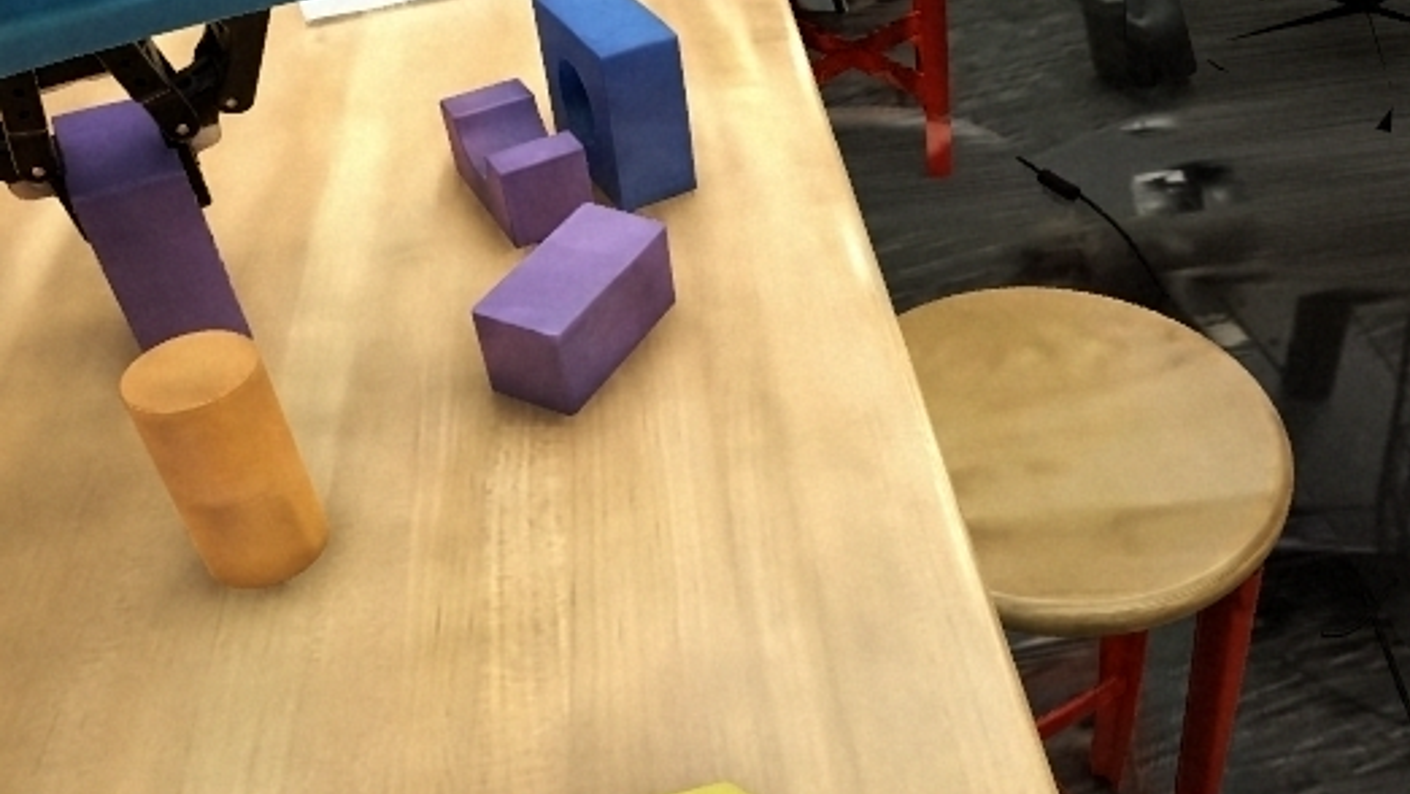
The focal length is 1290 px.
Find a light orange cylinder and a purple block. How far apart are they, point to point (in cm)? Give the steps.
Light orange cylinder: pixel (255, 460), depth ≈ 38.4 cm
Purple block: pixel (582, 328), depth ≈ 46.0 cm
Gap in the image plane ≈ 9.1 cm
Depth gap = 46.0 - 38.4 = 7.6 cm
Distance = √(gap in the image plane² + depth gap²) = √(9.1² + 7.6²) = 11.9 cm
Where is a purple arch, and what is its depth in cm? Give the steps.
Position in the image: (495, 122)
Edges: (470, 187), (545, 129)
Size in pixels = √((545 - 470)² + (187 - 129)²) = 95 px
Real size ≈ 4.2 cm
Distance from the camera = focal length × real size / size in pixels = 1290 × 4.2 / 95 = 57.0 cm
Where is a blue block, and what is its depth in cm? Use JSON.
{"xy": [592, 44], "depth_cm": 53.0}
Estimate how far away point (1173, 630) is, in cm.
162.5
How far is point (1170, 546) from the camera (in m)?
0.825
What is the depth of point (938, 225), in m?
2.337
